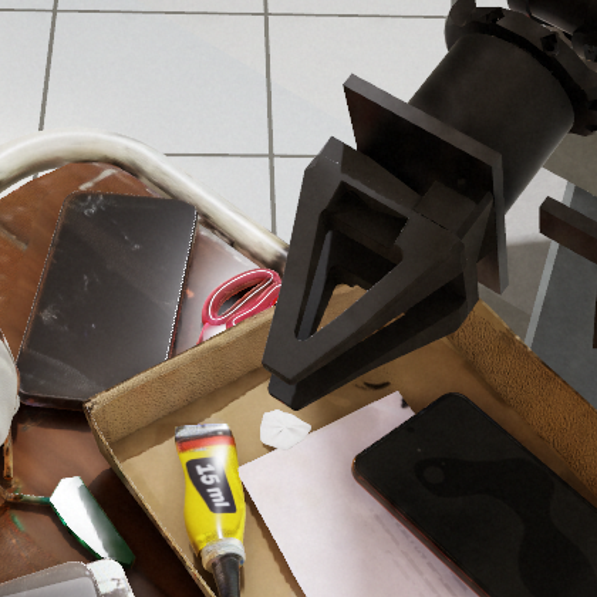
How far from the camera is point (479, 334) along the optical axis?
2.351ft

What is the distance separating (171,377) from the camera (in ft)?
2.20

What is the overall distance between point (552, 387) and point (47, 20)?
1.54 meters

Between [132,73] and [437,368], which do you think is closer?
[437,368]

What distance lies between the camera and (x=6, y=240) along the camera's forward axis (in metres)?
0.77

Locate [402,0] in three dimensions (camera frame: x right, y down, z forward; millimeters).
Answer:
(158, -449, 2151)

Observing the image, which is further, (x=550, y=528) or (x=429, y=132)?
(x=550, y=528)

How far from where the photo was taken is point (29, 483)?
0.66 metres

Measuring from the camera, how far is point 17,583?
59.9cm

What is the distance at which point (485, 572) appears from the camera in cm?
62.5

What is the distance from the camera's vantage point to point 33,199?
79.0 centimetres

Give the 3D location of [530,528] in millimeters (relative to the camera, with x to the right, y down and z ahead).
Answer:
(107, 105, 644)

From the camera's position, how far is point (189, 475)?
0.66 meters

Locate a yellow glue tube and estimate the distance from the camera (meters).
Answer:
(199, 461), 0.659 meters

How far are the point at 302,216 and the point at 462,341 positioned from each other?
0.23 meters

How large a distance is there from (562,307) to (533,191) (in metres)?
0.34

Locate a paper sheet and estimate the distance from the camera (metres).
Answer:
(316, 496), 0.655 metres

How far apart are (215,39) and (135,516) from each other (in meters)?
1.49

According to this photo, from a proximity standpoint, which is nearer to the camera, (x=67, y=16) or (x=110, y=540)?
(x=110, y=540)
